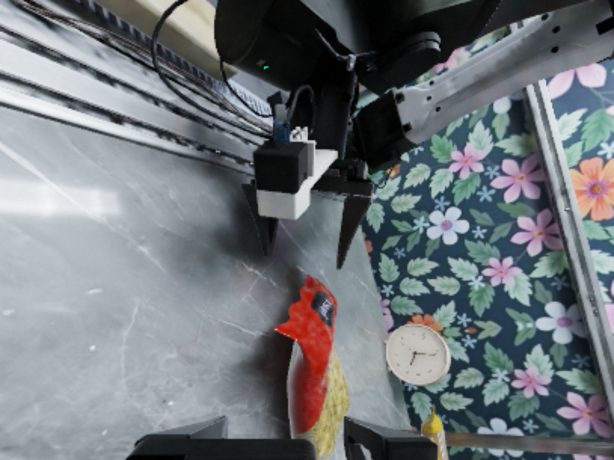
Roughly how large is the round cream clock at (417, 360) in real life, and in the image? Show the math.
Physical span: about 12.3 cm
Opposite edges: (417, 324), (417, 385)
Span in the image = 385 - 324 = 61 px
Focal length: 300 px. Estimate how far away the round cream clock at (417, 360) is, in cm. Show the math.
Distance from the camera = focal length * physical span / span in the image = 300 * 12.3 / 61 = 60.5 cm
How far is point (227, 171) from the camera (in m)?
0.323
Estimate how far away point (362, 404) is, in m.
0.494
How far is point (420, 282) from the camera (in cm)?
75.4
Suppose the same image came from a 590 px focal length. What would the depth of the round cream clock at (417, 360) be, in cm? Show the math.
Distance from the camera = focal length * physical span / span in the image = 590 * 12.3 / 61 = 119.0 cm
